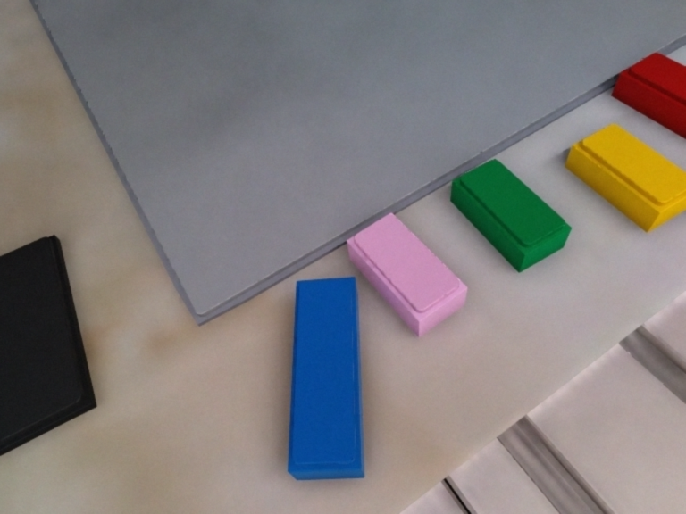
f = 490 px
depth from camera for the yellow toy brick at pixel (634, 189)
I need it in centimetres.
Roughly 13.6 centimeters.

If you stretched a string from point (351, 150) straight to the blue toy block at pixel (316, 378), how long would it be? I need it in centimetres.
8.3 centimeters or so.

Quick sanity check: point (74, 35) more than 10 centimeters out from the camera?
Yep

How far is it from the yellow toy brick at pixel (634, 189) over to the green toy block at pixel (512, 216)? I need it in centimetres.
~3.6 centimeters

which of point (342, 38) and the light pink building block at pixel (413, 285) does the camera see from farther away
Point (342, 38) is further away.

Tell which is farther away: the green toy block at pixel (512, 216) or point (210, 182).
Point (210, 182).

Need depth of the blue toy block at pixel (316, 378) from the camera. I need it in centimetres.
Somewhere near 11.4 centimeters.

